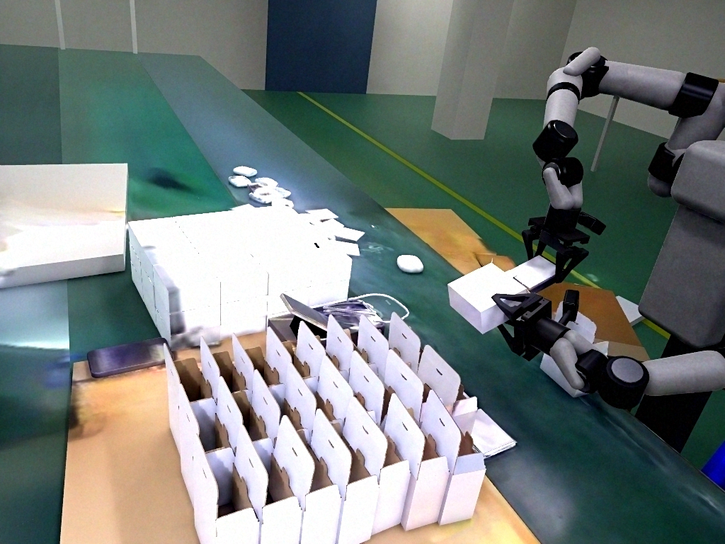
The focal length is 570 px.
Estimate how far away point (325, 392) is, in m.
0.880
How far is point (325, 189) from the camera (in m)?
2.084
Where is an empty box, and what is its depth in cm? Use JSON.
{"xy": [355, 508], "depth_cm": 74.2}
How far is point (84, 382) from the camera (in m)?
1.010
